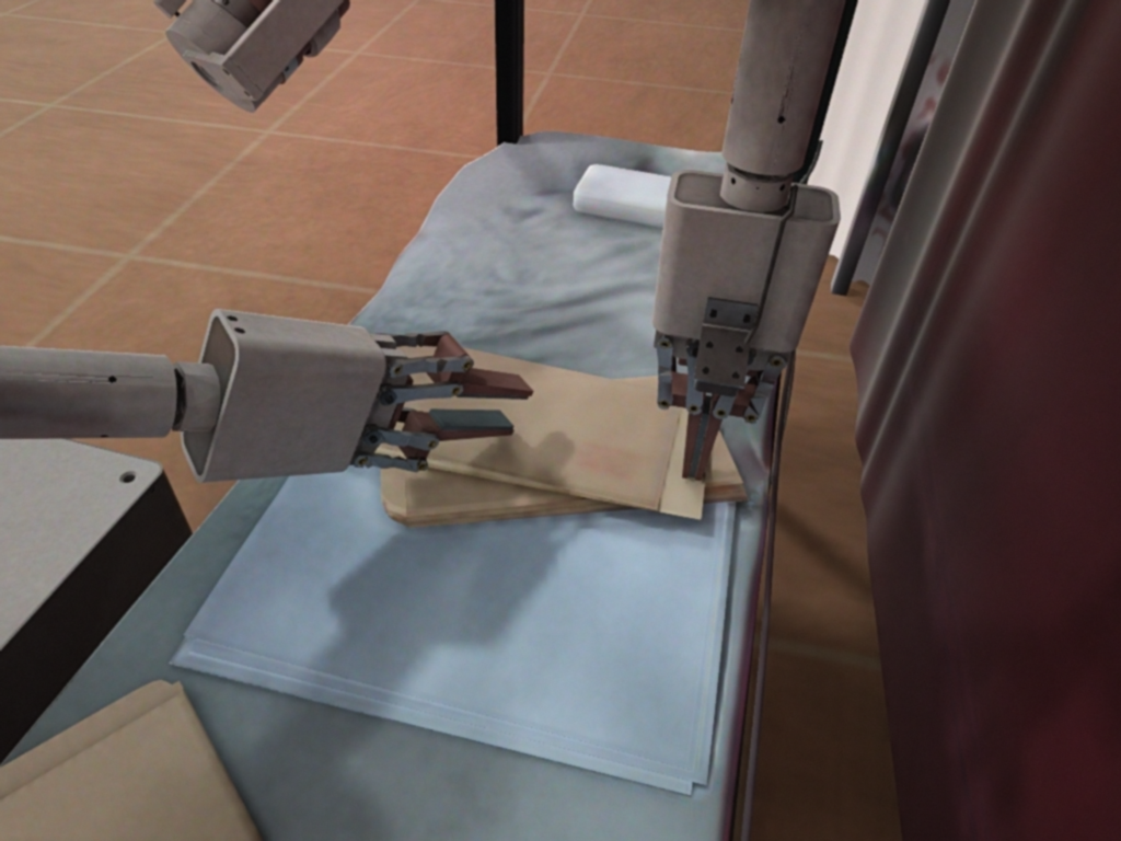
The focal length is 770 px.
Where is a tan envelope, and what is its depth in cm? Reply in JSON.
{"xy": [681, 499], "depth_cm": 51.5}
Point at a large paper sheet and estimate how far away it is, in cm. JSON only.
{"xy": [564, 589], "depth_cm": 47.8}
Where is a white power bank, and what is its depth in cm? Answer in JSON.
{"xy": [648, 199], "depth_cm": 78.9}
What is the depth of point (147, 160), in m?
1.824
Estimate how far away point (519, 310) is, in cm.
68.8
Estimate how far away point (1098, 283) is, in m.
0.594
